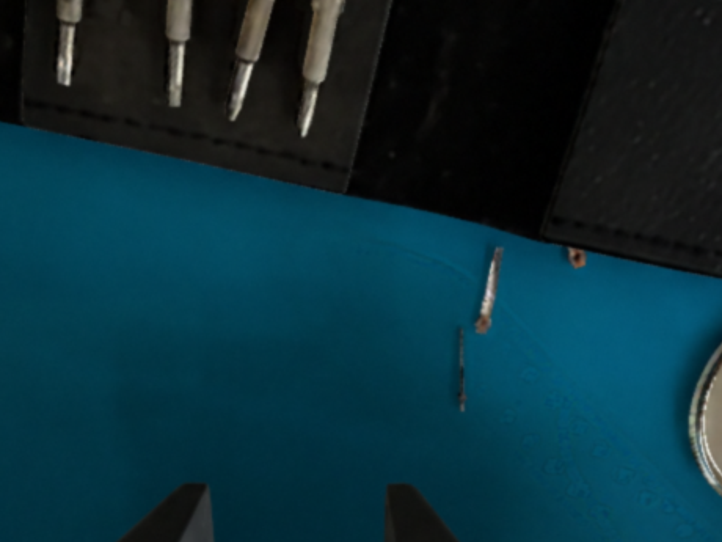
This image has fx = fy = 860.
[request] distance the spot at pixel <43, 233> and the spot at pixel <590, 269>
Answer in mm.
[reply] 82 mm
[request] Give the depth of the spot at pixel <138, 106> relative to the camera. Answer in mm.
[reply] 116 mm
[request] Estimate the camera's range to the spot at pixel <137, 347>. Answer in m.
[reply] 0.134 m
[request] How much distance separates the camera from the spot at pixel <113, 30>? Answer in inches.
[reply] 4.4 in
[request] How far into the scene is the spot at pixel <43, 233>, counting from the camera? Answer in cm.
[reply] 12.6 cm
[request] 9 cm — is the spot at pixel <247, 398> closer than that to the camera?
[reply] no
